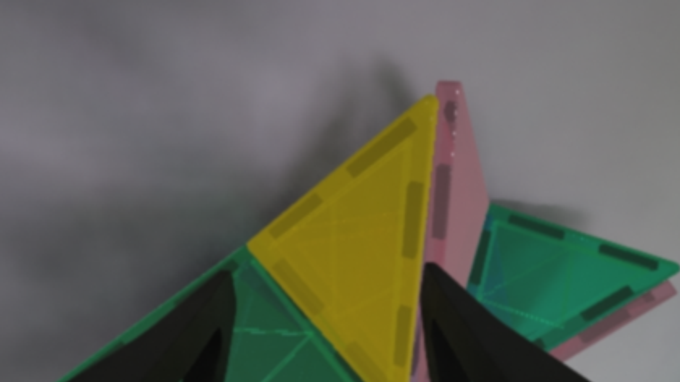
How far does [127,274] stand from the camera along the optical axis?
0.13m

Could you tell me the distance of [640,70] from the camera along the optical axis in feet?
0.52

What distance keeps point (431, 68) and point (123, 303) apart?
0.12m

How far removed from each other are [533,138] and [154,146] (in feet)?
0.42

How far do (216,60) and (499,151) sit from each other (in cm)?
10.2

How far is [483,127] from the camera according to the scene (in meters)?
0.15

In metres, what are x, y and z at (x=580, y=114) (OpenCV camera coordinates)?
(0.094, -0.030, 0.158)

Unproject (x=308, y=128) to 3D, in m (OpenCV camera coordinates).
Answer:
(-0.009, -0.019, 0.127)

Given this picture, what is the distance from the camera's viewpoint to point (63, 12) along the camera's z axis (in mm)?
99

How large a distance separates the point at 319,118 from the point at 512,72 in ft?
0.23

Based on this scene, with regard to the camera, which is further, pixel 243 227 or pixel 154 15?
pixel 243 227

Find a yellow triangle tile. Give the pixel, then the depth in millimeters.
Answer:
(361, 250), 108 millimeters

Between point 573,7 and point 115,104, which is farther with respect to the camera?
point 573,7

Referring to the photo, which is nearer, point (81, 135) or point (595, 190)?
point (81, 135)

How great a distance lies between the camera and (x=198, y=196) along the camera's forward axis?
12.4 cm

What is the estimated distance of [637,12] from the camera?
5.85 inches

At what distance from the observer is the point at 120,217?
4.71 inches

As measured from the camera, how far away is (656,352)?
0.795 feet
